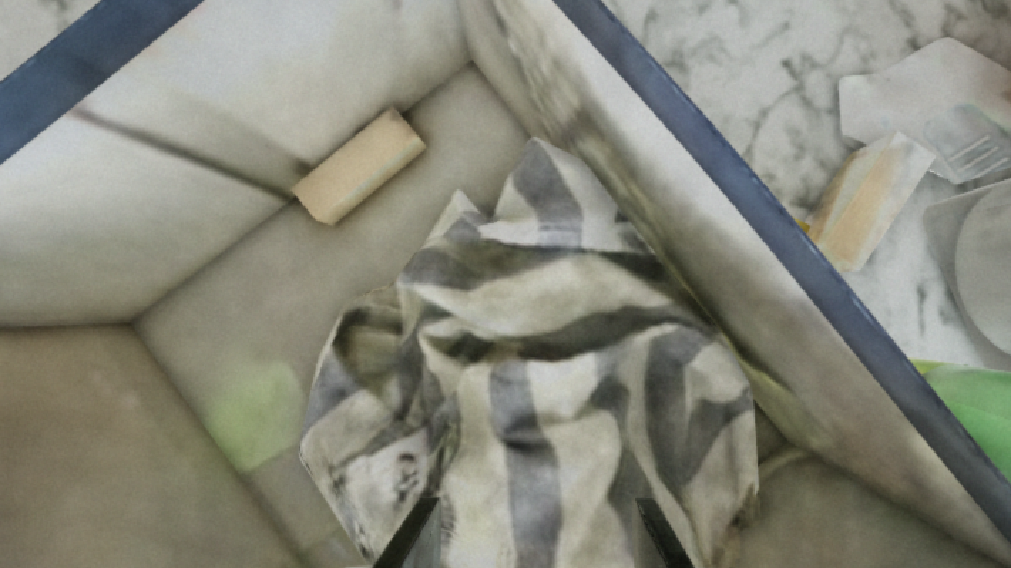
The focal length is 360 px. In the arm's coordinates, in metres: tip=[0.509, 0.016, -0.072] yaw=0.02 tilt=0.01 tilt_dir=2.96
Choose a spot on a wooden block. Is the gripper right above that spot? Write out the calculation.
Wooden block: pixel (390, 154)
Going straight down, the gripper lands at: (538, 492)
Gap right in the image ~ -0.086 m
Gap up in the image ~ 0.155 m
Image right, in the arm's axes = (cos(yaw), sin(yaw)) = (cos(0.02), sin(0.02)) = (1.000, 0.020)
Image up, in the arm's axes = (-sin(yaw), cos(yaw)) = (-0.020, 1.000)
Move = gap right * image right + gap up * image up = -0.086 * (1.000, 0.020) + 0.155 * (-0.020, 1.000) = (-0.089, 0.153) m
New position = tip + move = (0.509, 0.016) + (-0.089, 0.153) = (0.420, 0.169) m
Length of the move = sqrt((-0.089)**2 + 0.153**2) = 0.177 m
Lined up (within 0.02 m)? 0.177 >= 0.02, so no
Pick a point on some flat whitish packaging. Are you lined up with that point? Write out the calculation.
Flat whitish packaging: pixel (953, 113)
Going straight down, the gripper lands at: (538, 492)
Gap right in the image ~ 0.240 m
Gap up in the image ~ 0.179 m
Image right, in the arm's axes = (cos(yaw), sin(yaw)) = (cos(0.02), sin(0.02)) = (1.000, 0.020)
Image up, in the arm's axes = (-sin(yaw), cos(yaw)) = (-0.020, 1.000)
Move = gap right * image right + gap up * image up = 0.240 * (1.000, 0.020) + 0.179 * (-0.020, 1.000) = (0.236, 0.184) m
New position = tip + move = (0.509, 0.016) + (0.236, 0.184) = (0.745, 0.200) m
Length of the move = sqrt(0.236**2 + 0.184**2) = 0.299 m
Lined up (within 0.02 m)? 0.299 >= 0.02, so no
